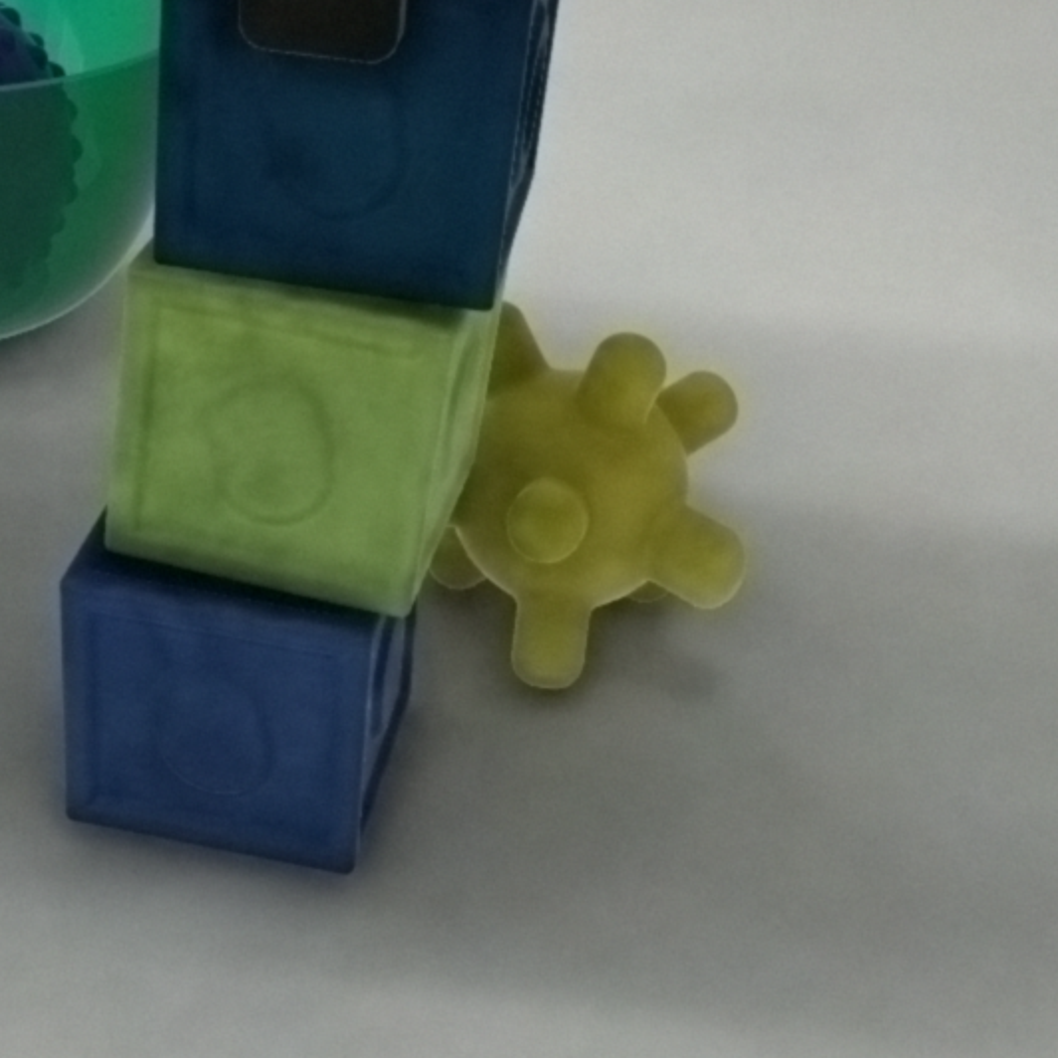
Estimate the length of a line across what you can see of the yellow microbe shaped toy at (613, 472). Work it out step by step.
True size ≈ 7.2 cm
Endpoints: (553, 688), (650, 340)
Apparent size = √((650 - 553)² + (688 - 340)²) = 361 px
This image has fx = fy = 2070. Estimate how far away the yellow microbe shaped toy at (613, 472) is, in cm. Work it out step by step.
Distance = focal length · true size / apparent size = 2070 · 7.2 / 361 = 41.3 cm
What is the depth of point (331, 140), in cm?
30.7
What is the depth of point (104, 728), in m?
0.362
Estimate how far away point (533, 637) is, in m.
0.409
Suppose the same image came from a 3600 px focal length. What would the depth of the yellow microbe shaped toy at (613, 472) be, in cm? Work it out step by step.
Distance = focal length · true size / apparent size = 3600 · 7.2 / 361 = 71.8 cm
